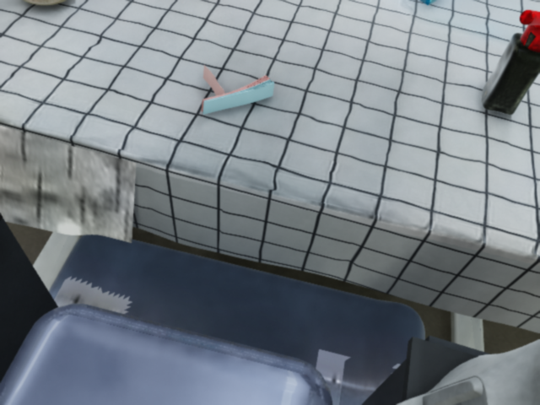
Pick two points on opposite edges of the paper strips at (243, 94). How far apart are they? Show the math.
Actual span ≈ 7.8 cm
Edge pixels: (201, 111), (274, 83)
Span in the image = sqrt((274 - 201)^2 + (111 - 83)^2) = 78 px
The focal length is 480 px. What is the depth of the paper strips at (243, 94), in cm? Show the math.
Distance = focal length * actual span / span in the image = 480 * 7.8 / 78 = 48.0 cm
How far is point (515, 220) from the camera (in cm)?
42.5
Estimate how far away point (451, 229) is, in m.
0.41
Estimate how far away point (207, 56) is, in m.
0.52
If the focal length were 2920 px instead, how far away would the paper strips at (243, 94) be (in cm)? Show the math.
Distance = focal length * actual span / span in the image = 2920 * 7.8 / 78 = 292.0 cm
